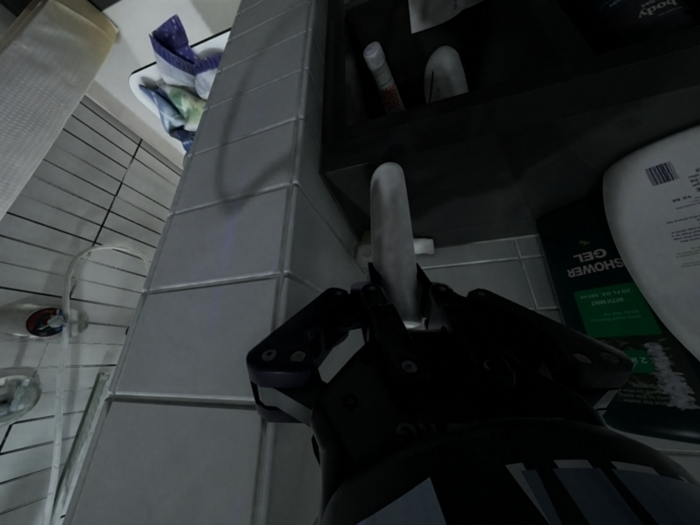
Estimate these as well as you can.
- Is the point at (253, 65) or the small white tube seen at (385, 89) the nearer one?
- The nearer one is the point at (253, 65).
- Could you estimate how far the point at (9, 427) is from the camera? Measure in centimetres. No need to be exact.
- Roughly 67 centimetres.
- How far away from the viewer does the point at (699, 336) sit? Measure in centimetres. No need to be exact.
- Somewhere near 16 centimetres.
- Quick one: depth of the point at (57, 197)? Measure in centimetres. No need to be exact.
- Estimated at 81 centimetres.
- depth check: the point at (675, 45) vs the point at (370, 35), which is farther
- the point at (370, 35)
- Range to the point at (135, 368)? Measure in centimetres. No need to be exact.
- Roughly 16 centimetres from the viewpoint.
